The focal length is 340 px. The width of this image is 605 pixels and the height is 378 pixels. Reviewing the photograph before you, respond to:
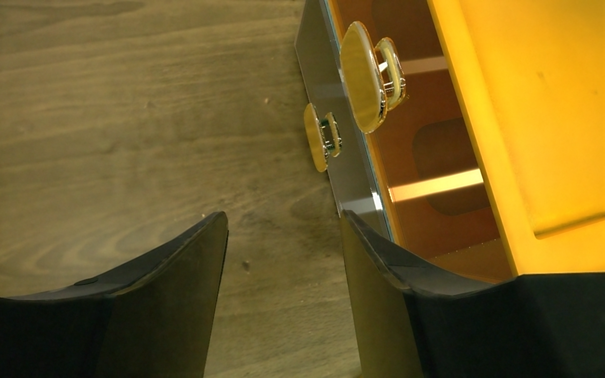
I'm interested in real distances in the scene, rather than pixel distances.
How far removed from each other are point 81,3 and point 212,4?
8.8 centimetres

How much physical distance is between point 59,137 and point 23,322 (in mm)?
213

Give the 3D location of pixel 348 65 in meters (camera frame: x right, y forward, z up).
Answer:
(0.018, 0.133, 0.049)

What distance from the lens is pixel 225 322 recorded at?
21.5 centimetres

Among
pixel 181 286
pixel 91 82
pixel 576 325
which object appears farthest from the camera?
pixel 91 82

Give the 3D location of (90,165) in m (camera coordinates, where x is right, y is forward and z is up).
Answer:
(-0.137, 0.216, 0.015)

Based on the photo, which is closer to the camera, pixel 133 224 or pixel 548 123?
pixel 548 123

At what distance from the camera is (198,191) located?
224 millimetres

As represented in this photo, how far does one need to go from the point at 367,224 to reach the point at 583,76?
0.269 ft

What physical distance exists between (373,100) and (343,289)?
14.9cm

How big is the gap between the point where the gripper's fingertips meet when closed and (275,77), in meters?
0.14

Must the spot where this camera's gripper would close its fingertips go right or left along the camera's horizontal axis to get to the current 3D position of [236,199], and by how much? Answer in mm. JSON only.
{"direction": "left", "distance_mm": 36}

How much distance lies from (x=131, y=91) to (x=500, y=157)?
0.736 ft

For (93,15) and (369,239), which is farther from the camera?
(93,15)

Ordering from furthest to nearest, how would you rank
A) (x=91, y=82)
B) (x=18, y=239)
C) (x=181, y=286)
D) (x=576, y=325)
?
(x=91, y=82)
(x=18, y=239)
(x=181, y=286)
(x=576, y=325)

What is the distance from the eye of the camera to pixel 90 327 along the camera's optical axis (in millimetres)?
60

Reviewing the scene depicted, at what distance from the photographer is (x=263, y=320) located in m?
0.22

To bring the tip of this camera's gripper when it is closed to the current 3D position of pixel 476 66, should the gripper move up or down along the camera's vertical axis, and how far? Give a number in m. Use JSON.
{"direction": "up", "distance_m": 0.040}

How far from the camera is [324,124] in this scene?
0.634 ft

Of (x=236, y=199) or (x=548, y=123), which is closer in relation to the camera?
(x=548, y=123)

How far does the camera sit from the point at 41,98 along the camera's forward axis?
0.713 ft

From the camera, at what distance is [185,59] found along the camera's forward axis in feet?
0.77

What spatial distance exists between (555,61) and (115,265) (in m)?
0.24

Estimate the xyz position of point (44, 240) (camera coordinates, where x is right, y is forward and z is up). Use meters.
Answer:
(-0.158, 0.206, -0.031)

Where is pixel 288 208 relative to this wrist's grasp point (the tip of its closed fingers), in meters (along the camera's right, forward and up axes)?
(-0.002, 0.090, -0.008)

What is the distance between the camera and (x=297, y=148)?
23.9 cm

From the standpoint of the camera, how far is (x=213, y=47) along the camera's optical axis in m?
0.24
